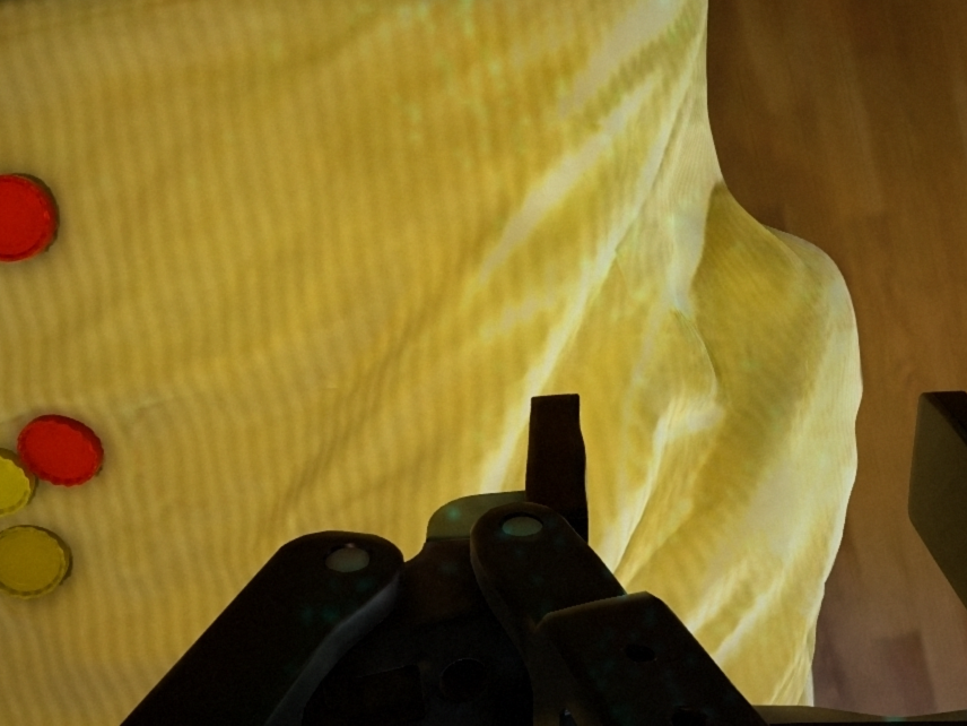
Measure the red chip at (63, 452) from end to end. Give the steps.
Physical size ≈ 3.2 cm
Endpoints: (21, 431), (97, 469)
Size in the image = √((97 − 21)² + (469 − 431)²) = 85 px
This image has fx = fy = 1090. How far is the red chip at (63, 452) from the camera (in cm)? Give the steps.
Depth = focal length × physical size / size in the image = 1090 × 3.2 / 85 = 41.0 cm
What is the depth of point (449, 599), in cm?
11.4
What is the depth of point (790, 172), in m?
1.230
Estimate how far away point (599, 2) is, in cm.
43.3
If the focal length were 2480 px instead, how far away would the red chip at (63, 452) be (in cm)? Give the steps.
Depth = focal length × physical size / size in the image = 2480 × 3.2 / 85 = 93.4 cm
